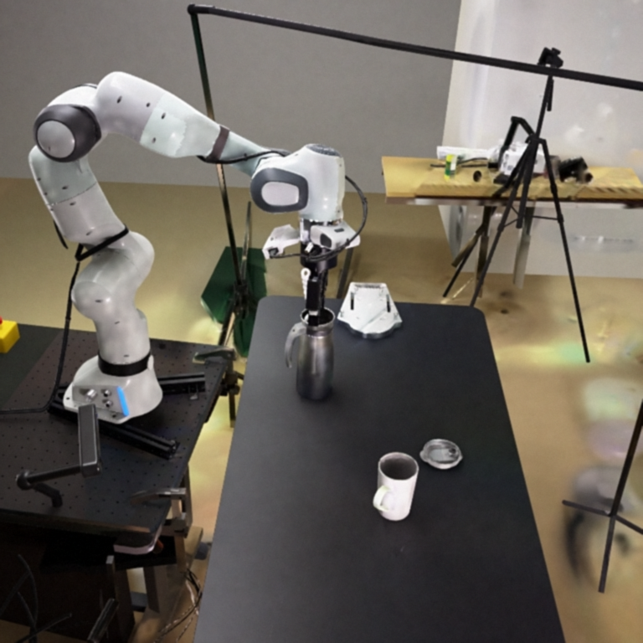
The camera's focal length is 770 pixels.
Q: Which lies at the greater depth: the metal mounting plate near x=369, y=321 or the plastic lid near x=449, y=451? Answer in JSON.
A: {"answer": "metal mounting plate"}
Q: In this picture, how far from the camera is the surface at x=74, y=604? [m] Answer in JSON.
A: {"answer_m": 2.11}
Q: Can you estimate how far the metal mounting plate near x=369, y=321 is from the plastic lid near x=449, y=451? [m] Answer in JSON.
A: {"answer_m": 0.55}
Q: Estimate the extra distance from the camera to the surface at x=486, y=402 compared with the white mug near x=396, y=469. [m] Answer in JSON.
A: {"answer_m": 0.33}
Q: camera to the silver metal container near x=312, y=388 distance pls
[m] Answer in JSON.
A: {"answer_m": 1.96}
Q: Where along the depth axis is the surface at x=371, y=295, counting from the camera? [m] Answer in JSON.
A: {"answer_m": 2.37}
